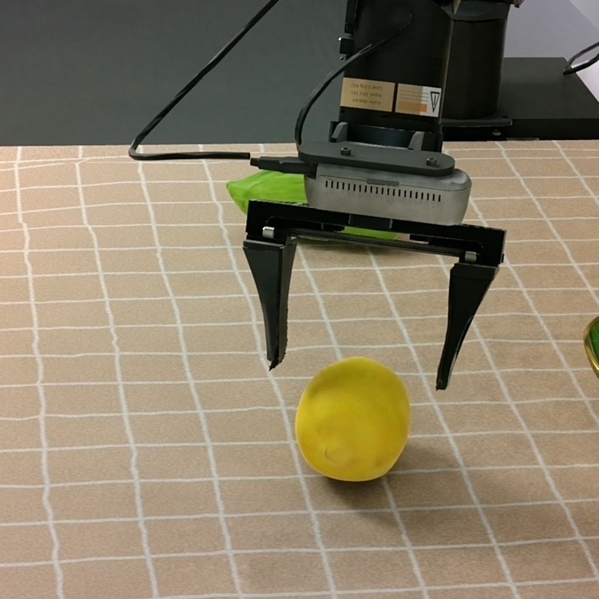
<question>How wide do my fingers need to spread to hold the yellow lemon seen at [358, 402]? (in centimetres) Leave out the unit.</question>
<answer>6.3</answer>
<question>depth of the yellow lemon seen at [358, 402]
(in centimetres) Leave out the unit.</question>
<answer>115.2</answer>
